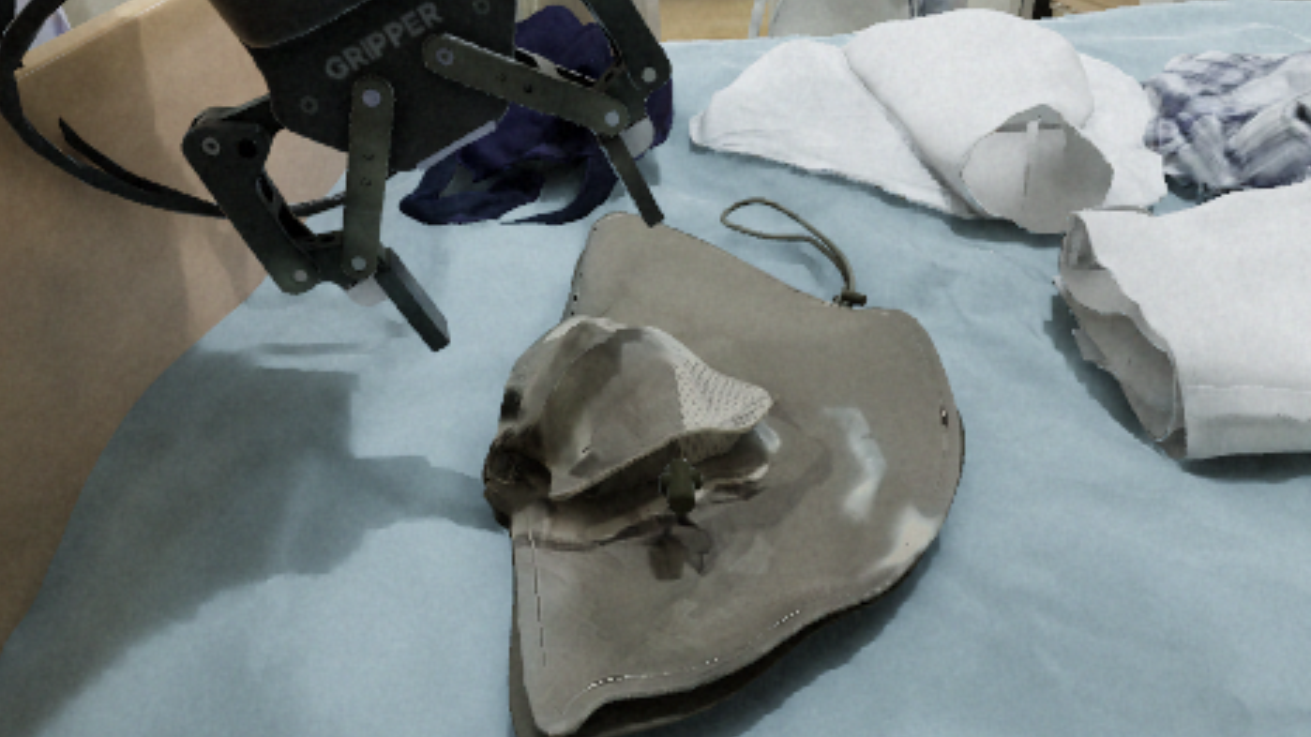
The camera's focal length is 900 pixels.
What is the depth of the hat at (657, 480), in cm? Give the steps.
Physical size ≈ 19.5 cm
Edge pixels: (486, 501), (964, 444)
Size in pixels = √((964 - 486)² + (501 - 444)²) = 481 px
Distance = focal length × physical size / size in pixels = 900 × 19.5 / 481 = 36.5 cm
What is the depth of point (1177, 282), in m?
0.44
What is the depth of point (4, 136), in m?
0.30
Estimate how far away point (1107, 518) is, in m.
0.35
